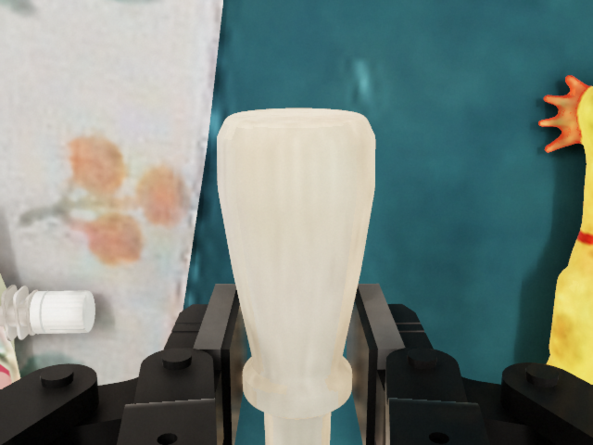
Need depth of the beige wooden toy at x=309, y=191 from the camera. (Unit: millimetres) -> Estimated at 118 millimetres.
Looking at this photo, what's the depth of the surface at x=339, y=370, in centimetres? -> 14.0 centimetres from the camera.
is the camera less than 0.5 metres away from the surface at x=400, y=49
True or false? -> true
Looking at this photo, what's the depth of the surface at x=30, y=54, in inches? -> The surface at x=30, y=54 sits about 8.5 inches away.
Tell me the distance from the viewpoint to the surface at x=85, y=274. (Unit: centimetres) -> About 23.6 centimetres.
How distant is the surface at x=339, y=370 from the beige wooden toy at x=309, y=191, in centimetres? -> roughly 4.3 centimetres
